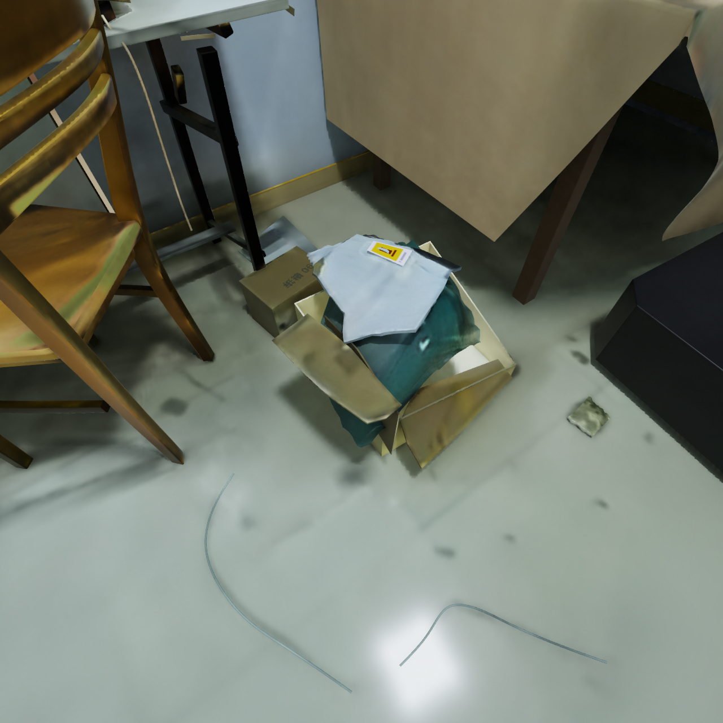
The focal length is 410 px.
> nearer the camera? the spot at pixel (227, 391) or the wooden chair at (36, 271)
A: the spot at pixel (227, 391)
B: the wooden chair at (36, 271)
B
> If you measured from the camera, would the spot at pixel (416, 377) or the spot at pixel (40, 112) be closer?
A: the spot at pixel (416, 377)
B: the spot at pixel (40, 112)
B
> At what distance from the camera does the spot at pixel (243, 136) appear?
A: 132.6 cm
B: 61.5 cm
A
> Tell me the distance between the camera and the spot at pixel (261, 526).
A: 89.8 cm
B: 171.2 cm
A
